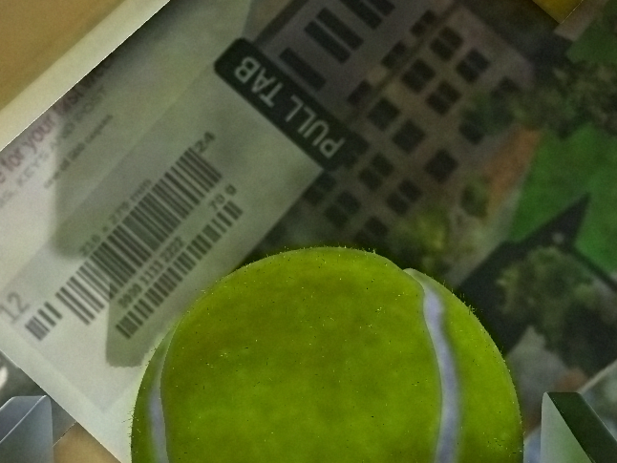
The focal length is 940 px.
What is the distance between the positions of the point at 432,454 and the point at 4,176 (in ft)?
0.380

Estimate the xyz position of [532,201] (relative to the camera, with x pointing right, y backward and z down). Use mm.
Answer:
(48, -200, -6)

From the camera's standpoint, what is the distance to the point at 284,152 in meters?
0.202

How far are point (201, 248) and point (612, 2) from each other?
104 mm

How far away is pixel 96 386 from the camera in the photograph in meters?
0.200

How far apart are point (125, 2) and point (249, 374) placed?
0.264 ft

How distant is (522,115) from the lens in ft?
0.663

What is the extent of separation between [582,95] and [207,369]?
0.352 feet

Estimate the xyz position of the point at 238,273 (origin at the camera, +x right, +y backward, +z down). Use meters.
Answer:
(-0.012, -0.160, 0.007)

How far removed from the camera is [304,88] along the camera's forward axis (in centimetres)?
20.3

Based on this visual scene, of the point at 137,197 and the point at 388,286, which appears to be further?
the point at 137,197

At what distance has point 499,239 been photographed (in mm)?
200

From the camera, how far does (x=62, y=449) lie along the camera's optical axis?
204 mm

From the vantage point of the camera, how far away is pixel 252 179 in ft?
0.662

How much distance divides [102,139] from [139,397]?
6.9 cm

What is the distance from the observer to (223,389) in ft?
0.457

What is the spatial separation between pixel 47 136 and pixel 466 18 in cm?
9.4

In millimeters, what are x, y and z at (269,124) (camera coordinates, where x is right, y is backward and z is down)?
(-8, -202, -23)

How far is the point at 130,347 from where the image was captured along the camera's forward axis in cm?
20.0

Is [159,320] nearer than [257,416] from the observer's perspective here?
No

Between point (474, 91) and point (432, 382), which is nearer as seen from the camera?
point (432, 382)
